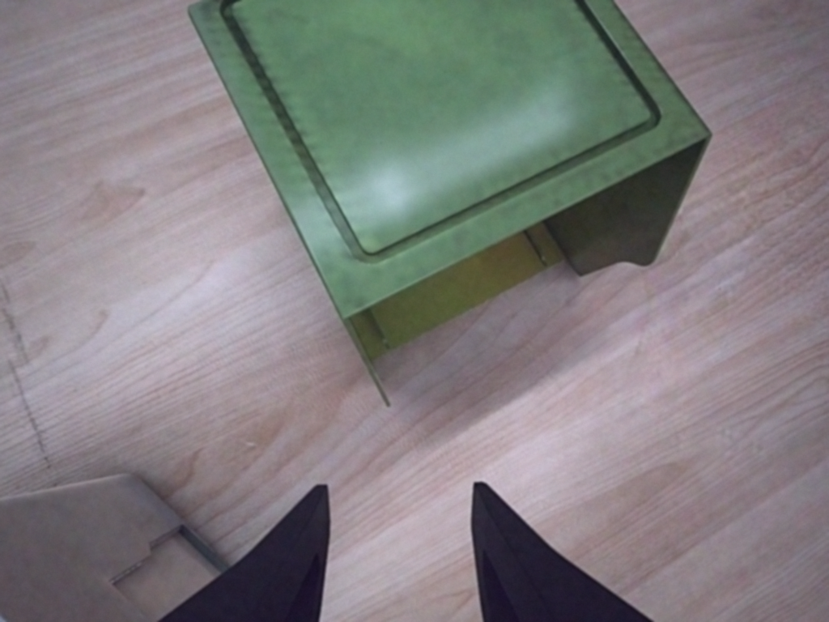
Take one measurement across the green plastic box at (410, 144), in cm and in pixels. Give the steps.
Physical size ≈ 13.8 cm
Endpoints: (285, 208), (636, 31)
Size in the image = √((636 - 285)² + (208 - 31)²) = 393 px
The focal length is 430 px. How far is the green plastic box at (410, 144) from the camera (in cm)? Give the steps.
Distance = focal length × physical size / size in the image = 430 × 13.8 / 393 = 15.1 cm
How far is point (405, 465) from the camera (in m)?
0.239
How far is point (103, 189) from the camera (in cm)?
26.2
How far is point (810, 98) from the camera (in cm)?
30.8
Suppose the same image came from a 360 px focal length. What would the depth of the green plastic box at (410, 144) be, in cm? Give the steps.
Distance = focal length × physical size / size in the image = 360 × 13.8 / 393 = 12.6 cm
